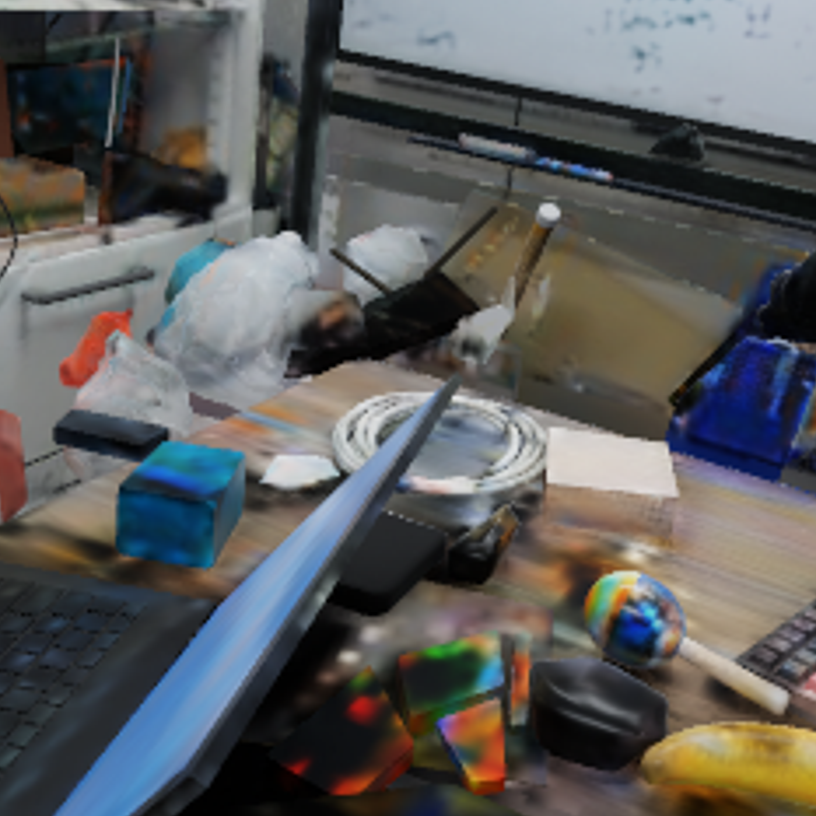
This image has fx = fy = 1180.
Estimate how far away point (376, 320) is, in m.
1.392
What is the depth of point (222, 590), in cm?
69.6
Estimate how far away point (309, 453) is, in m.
0.881
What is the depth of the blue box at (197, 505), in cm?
76.1
